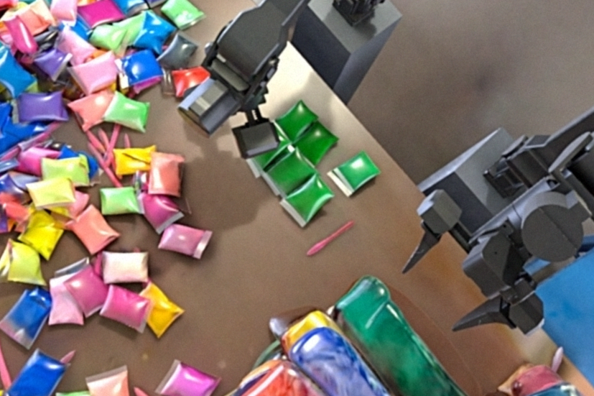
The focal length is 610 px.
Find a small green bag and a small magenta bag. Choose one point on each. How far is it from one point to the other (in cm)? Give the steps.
Small green bag: pixel (353, 180), depth ≈ 104.2 cm
Small magenta bag: pixel (90, 11), depth ≈ 102.7 cm
Gap in the image plane ≈ 52.7 cm
Depth gap = 104.2 - 102.7 = 1.5 cm
Distance = sqrt(gap in the image plane^2 + depth gap^2) = sqrt(52.7^2 + 1.5^2) = 52.7 cm
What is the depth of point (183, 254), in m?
0.968
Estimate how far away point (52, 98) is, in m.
0.968
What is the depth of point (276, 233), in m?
1.010
